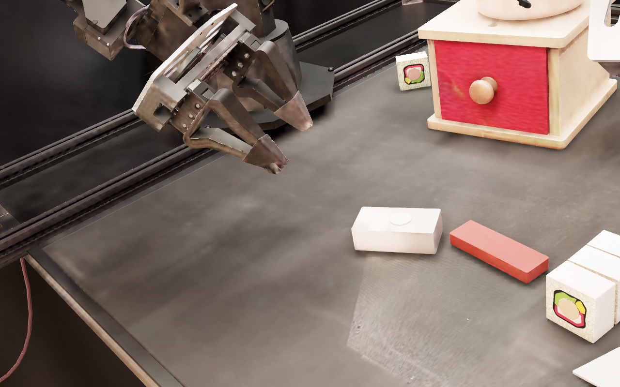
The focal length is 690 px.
Quick one: the white rectangular block at (410,223) nearer the lens than the sushi slice at (577,303)? Answer in JSON. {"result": false}
closer to camera: the spot at (21,54) or the spot at (382,338)? Answer in JSON. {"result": "spot at (382,338)"}
I'd like to know which is nearer the camera: the spot at (54,123) or the spot at (536,333). Answer in JSON. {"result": "spot at (536,333)"}
Estimate the distance from the camera to the spot at (460,360). In centimetres, please. Answer in JSON. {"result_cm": 44.7}
